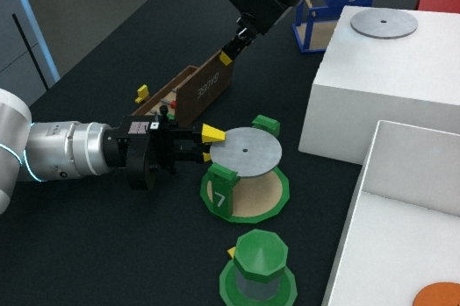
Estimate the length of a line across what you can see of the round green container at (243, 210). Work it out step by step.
Real size ≈ 15.0 cm
Edges: (200, 191), (289, 198)
Size in pixels = √((289 − 200)² + (198 − 191)²) = 89 px
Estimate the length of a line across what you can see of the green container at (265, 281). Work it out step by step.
Real size ≈ 10.3 cm
Edges: (223, 270), (295, 284)
Size in pixels = √((295 − 223)² + (284 − 270)²) = 73 px
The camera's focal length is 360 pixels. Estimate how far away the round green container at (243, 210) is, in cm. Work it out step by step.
Depth = focal length × real size / size in pixels = 360 × 15.0 / 89 = 60.7 cm
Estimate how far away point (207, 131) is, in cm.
55.9
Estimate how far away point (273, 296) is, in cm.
48.5
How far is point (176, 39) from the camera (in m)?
1.01
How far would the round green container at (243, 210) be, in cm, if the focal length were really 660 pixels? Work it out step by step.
Depth = focal length × real size / size in pixels = 660 × 15.0 / 89 = 111.2 cm
